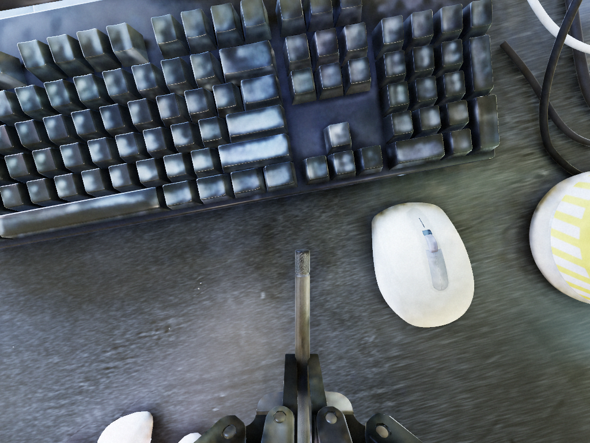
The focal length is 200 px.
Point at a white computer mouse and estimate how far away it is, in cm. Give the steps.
Position in the image: (406, 277)
Edge pixels: (406, 203), (437, 326)
Size in pixels = √((437 - 406)² + (326 - 203)²) = 127 px
Actual size ≈ 9.1 cm
Depth = focal length · actual size / size in pixels = 200 · 9.1 / 127 = 14.3 cm
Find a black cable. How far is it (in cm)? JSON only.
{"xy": [568, 18], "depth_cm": 12.7}
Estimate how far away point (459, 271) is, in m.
0.14
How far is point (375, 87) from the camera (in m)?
0.14
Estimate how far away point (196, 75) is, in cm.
12.8
